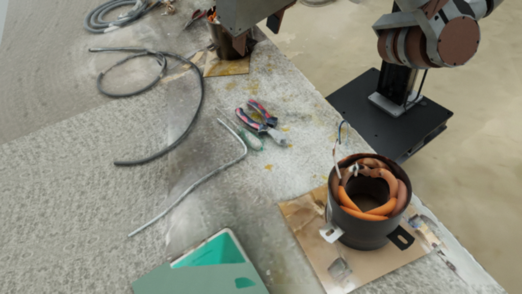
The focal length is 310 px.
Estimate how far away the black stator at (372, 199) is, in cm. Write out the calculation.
Actual size ≈ 16.2 cm
Endpoints: (364, 251), (380, 154)
Size in the image = √((380 - 364)² + (251 - 154)²) = 98 px
Depth = focal length · actual size / size in the image = 310 · 16.2 / 98 = 51.2 cm
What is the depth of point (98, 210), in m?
0.67
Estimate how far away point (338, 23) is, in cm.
262.8
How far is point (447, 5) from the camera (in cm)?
38.9
